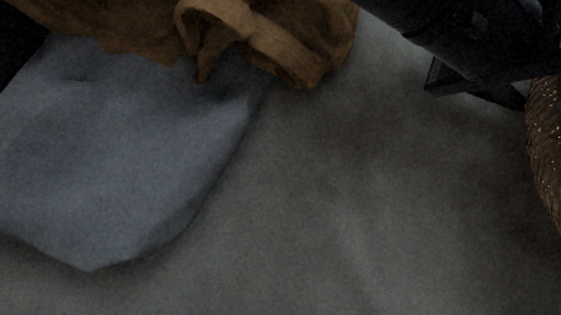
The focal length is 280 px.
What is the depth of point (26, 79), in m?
0.184
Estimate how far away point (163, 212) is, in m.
0.182
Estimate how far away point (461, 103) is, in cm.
26.6
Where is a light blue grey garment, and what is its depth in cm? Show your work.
Position in the image: (61, 163)
Endpoints: (10, 82), (203, 202)
Size in pixels = sqrt((203 - 10)^2 + (202 - 82)^2) = 227 px
Actual size ≈ 14.4 cm
Depth = focal length * actual size / size in pixels = 280 * 14.4 / 227 = 17.8 cm
